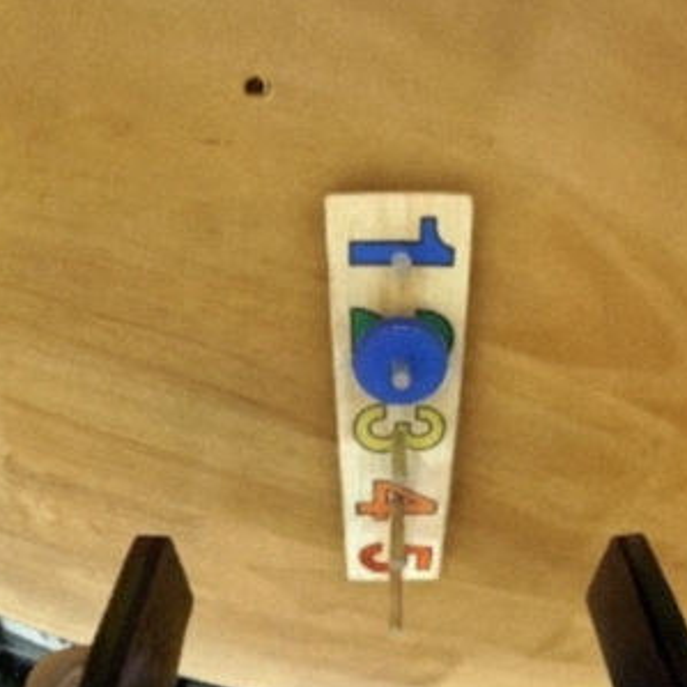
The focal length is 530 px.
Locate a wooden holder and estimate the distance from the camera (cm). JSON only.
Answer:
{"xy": [387, 265], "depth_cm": 20.0}

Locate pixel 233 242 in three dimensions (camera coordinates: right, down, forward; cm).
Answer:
(-4.4, -4.2, 21.1)

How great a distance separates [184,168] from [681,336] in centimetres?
22.9

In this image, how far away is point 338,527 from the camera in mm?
282

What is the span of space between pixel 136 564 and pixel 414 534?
0.678 feet

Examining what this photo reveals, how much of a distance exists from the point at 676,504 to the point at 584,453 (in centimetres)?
8.5

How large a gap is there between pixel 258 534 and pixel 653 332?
0.778ft

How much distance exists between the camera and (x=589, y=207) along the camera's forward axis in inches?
7.65

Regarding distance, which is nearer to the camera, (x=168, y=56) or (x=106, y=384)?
(x=168, y=56)

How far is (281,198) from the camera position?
20.2 centimetres

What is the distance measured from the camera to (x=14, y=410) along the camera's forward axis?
25.4 centimetres

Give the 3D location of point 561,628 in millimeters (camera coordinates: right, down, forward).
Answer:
(163, 205, 325)

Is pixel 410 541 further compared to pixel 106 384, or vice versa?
pixel 410 541

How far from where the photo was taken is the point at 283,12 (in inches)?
6.63

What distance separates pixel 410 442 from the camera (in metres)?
0.24

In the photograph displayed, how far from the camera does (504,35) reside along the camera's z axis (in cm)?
16.7

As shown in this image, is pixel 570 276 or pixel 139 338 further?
pixel 139 338

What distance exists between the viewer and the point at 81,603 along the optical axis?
0.34m
